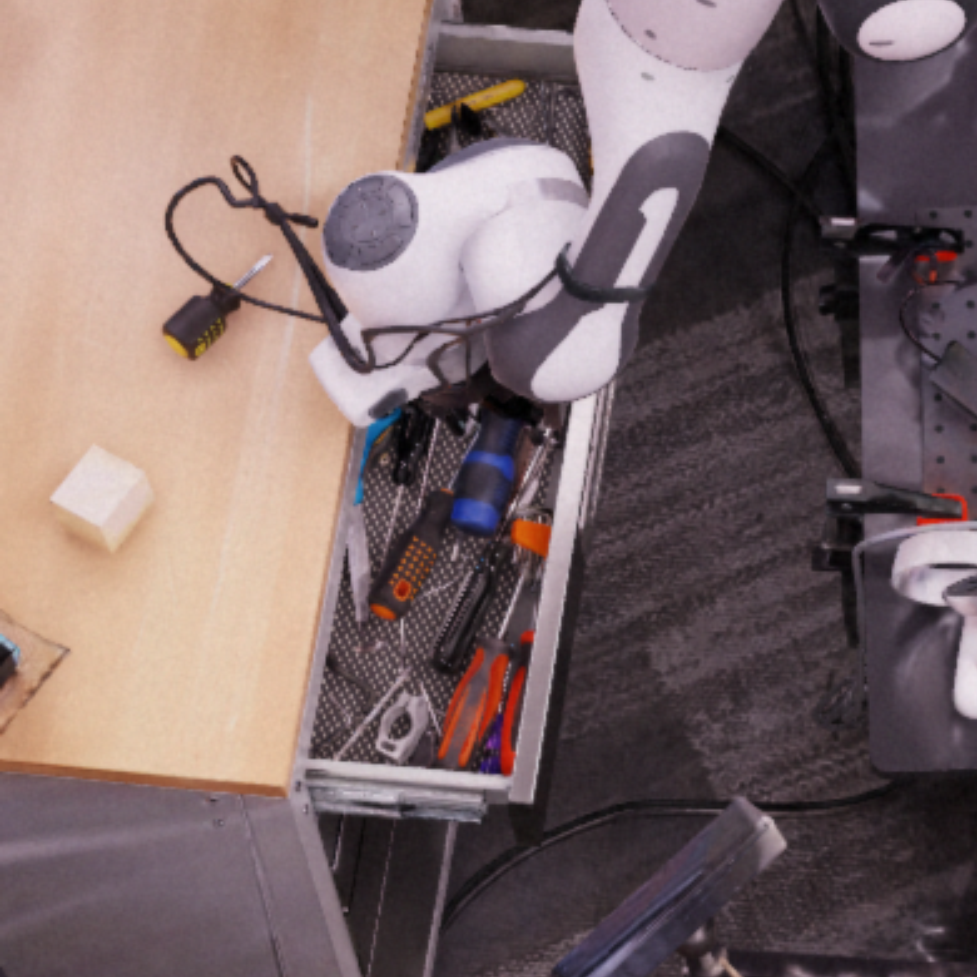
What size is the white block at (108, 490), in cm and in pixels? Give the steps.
Physical span ≈ 6.5 cm
Opposite edges: (75, 534), (130, 463)
Apparent span = √((130 - 75)² + (534 - 463)²) = 90 px
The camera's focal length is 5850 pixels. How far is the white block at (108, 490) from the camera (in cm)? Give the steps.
Distance = focal length × physical span / apparent span = 5850 × 6.5 / 90 = 422.5 cm
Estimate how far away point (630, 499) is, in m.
5.08
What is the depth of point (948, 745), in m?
4.15
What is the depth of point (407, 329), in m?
3.89
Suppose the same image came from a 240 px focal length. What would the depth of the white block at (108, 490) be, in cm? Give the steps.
Distance = focal length × physical span / apparent span = 240 × 6.5 / 90 = 17.3 cm
